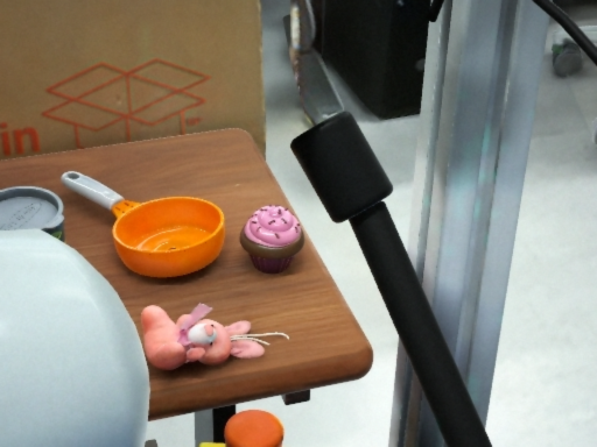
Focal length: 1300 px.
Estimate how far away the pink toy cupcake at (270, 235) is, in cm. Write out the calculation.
Physical size ≈ 5.1 cm
Endpoints: (255, 210), (289, 265)
Size in pixels = √((289 - 255)² + (265 - 210)²) = 65 px
Distance from the camera = focal length · physical size / size in pixels = 1300 · 5.1 / 65 = 102.0 cm
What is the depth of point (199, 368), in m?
0.943
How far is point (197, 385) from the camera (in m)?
0.929
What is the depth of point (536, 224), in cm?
244.2
